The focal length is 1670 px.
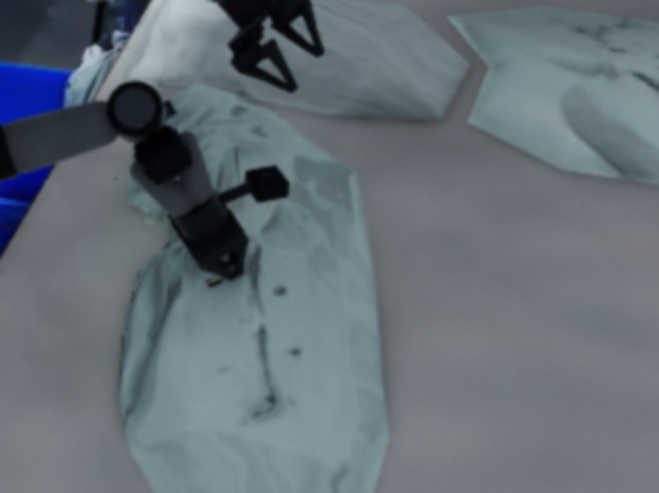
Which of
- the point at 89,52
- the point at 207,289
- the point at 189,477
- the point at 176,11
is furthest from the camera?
the point at 89,52

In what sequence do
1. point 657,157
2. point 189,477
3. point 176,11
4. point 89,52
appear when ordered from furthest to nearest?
1. point 89,52
2. point 176,11
3. point 657,157
4. point 189,477

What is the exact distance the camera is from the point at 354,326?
201.6cm

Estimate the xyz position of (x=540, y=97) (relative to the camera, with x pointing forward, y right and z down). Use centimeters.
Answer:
(241.4, 30.1, -21.2)

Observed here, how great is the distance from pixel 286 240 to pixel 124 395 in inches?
11.22

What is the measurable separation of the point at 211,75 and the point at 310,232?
0.494m

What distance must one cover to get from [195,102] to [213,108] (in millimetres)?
34

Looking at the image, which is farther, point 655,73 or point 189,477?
point 655,73

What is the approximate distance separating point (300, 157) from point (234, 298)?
0.283 metres

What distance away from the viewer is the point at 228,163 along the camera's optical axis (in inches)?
85.06

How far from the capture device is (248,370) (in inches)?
76.42

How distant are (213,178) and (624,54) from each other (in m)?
0.720

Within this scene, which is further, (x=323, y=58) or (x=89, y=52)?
(x=89, y=52)

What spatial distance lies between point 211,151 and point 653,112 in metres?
0.665

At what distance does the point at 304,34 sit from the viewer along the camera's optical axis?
8.135ft

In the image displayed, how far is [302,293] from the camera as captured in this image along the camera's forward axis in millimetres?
2023

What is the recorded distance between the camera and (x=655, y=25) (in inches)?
103.86

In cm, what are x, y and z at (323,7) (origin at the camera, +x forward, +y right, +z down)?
(254.6, -1.0, -36.4)

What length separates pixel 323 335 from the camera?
1.990m

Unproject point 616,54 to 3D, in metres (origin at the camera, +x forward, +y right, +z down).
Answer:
(2.510, 0.425, -0.284)

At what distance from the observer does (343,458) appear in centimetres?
187.9

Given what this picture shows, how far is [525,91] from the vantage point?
2431mm
